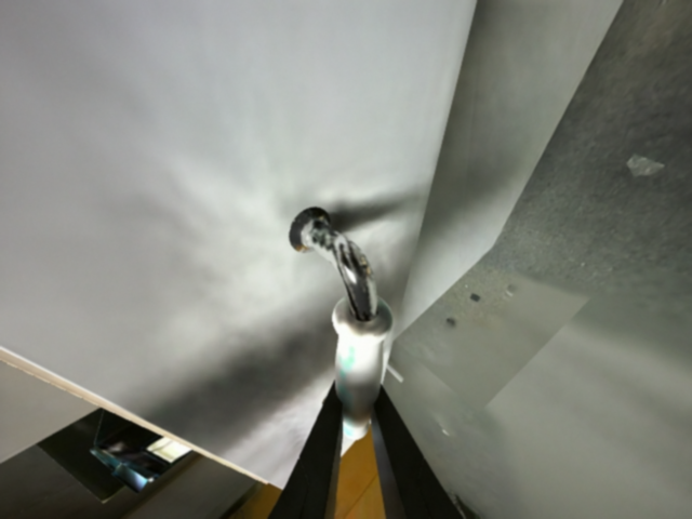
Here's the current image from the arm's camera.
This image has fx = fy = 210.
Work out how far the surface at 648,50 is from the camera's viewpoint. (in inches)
Somewhere near 16.2 in.
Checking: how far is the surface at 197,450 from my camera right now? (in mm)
It's roughly 149 mm from the lens.
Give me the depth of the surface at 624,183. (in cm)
The depth is 49.7 cm.
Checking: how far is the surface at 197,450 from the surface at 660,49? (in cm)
approx 92.1 cm
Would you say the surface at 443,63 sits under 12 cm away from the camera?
yep
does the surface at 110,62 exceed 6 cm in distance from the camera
nope
